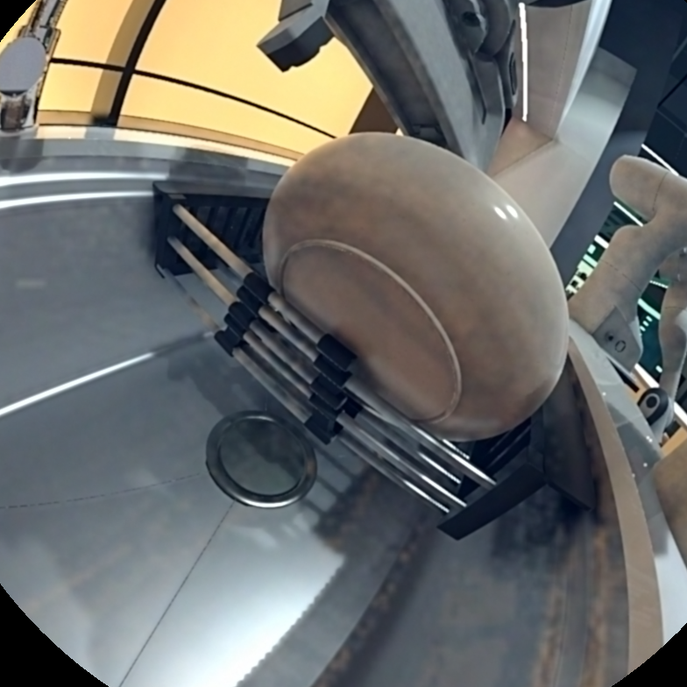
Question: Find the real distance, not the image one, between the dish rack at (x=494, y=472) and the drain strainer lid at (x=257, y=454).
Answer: 221 mm.

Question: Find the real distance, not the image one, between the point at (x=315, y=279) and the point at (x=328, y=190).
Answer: 46 mm.

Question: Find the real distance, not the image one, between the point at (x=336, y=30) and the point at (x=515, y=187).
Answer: 1796 mm.

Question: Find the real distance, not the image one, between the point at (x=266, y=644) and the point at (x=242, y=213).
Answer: 411 mm.

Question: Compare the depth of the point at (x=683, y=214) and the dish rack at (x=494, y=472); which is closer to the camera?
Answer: The dish rack at (x=494, y=472).

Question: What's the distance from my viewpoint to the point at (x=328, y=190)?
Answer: 108 mm.

